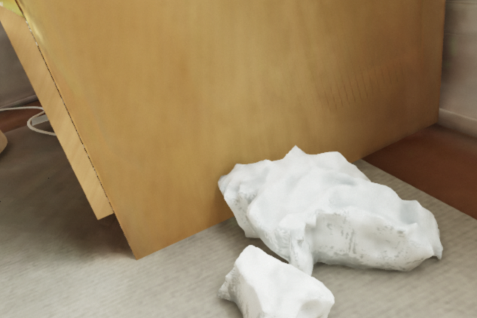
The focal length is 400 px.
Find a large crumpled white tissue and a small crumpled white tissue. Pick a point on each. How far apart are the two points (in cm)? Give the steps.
Large crumpled white tissue: at (320, 191), depth: about 35.4 cm
Small crumpled white tissue: at (258, 282), depth: about 31.4 cm
Offset in the image plane: about 9.6 cm
Depth offset = 35.4 - 31.4 = 4.0 cm
Total distance = sqrt(offset in the image plane^2 + depth offset^2) = sqrt(9.6^2 + 4.0^2) = 10.4 cm
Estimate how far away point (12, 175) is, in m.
0.737
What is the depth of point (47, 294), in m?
0.444
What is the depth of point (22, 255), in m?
0.518
